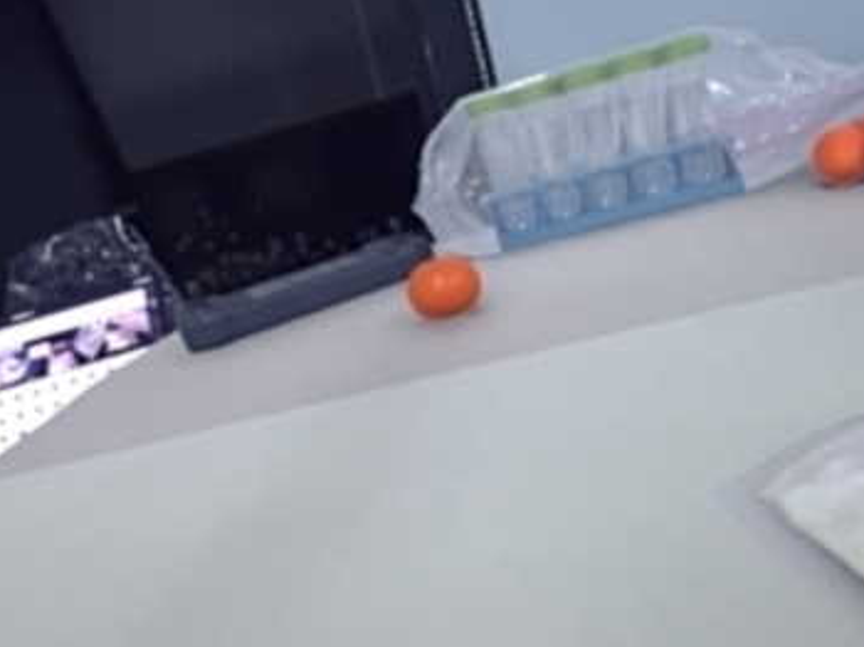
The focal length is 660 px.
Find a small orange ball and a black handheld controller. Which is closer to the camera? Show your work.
Small orange ball: at (452, 280), depth ≈ 37.3 cm
Black handheld controller: at (220, 329), depth ≈ 48.2 cm
Comparison: 37.3 < 48.2
Closer to the camera: small orange ball
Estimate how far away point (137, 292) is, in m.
0.771
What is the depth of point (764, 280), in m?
0.303
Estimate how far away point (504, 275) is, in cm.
46.0
